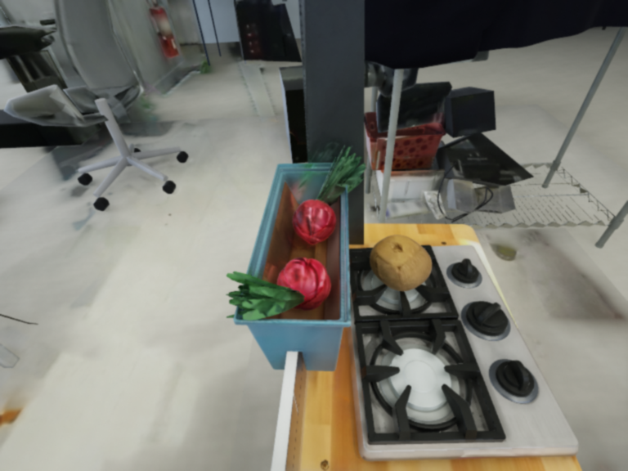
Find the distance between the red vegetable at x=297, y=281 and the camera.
The red vegetable at x=297, y=281 has a depth from the camera of 30.8 centimetres.
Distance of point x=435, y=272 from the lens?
From the look of it, point x=435, y=272 is 49.3 centimetres from the camera.
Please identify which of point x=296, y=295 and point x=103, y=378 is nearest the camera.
Between point x=296, y=295 and point x=103, y=378, the one closer to the camera is point x=296, y=295.
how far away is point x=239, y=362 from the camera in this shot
The camera depth at point x=239, y=362 is 103.8 centimetres.
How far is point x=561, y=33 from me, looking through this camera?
The depth of point x=561, y=33 is 81.8 centimetres.
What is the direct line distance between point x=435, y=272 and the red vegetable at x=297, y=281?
In the real scene, point x=435, y=272 and the red vegetable at x=297, y=281 are separated by 27.3 centimetres, point to point.
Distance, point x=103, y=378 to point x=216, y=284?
The 3D distance between point x=103, y=378 and point x=216, y=284 comes to 45.7 centimetres.
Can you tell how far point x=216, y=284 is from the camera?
The range from the camera to point x=216, y=284 is 128.4 centimetres.
